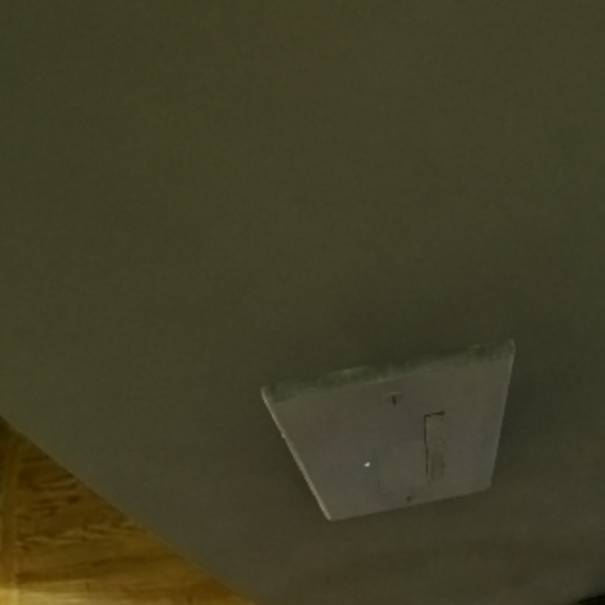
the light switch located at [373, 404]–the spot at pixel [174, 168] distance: 10.9 cm
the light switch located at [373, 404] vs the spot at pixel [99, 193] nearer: the spot at pixel [99, 193]
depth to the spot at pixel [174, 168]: 13.1 cm
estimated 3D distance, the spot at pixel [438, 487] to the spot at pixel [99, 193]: 20.5 cm
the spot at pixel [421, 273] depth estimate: 16.5 cm
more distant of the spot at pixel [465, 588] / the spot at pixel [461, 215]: the spot at pixel [465, 588]
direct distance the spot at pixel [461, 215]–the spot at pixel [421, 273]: 2.1 cm
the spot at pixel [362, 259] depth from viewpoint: 15.9 cm
